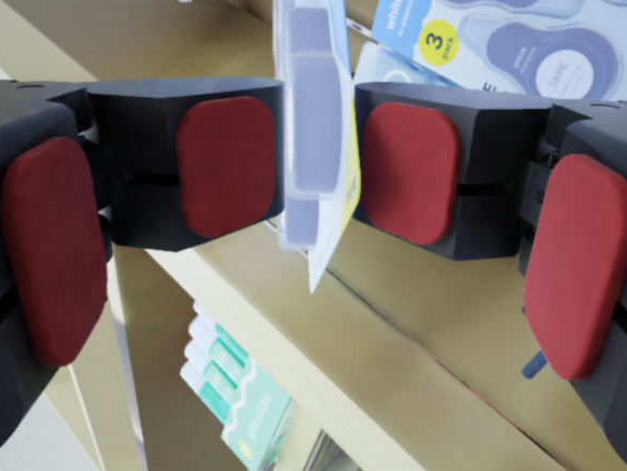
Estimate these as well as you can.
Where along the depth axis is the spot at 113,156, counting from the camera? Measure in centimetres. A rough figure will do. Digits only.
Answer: 11
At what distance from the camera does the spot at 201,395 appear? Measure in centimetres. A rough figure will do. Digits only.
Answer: 39
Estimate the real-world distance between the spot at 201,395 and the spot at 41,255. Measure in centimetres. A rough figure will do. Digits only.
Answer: 35
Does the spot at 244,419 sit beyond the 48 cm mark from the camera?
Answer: no
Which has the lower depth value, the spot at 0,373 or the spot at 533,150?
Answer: spot at 0,373
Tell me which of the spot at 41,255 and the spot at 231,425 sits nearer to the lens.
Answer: spot at 41,255
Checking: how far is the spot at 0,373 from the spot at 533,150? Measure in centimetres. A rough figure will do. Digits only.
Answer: 11
